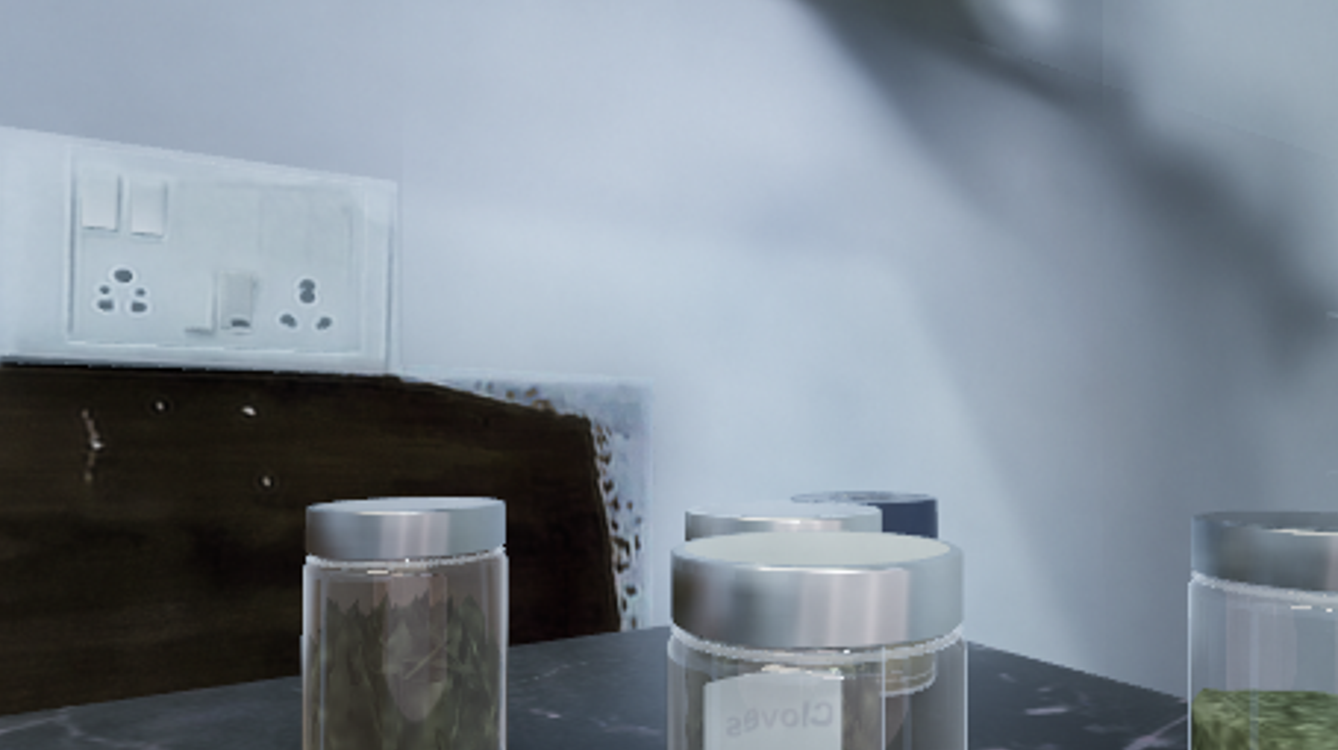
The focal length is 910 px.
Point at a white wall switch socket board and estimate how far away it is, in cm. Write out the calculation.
Position in the image: (272, 242)
Opposite edges: (194, 367), (200, 153)
Size in the image = sqrt((200 - 194)**2 + (367 - 153)**2) = 214 px
Physical size ~ 15.4 cm
Depth = focal length * physical size / size in the image = 910 * 15.4 / 214 = 65.5 cm
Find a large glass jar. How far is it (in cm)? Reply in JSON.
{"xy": [380, 701], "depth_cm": 35.0}
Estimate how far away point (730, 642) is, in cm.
21.3
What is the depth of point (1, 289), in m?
0.589
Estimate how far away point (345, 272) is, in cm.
69.6
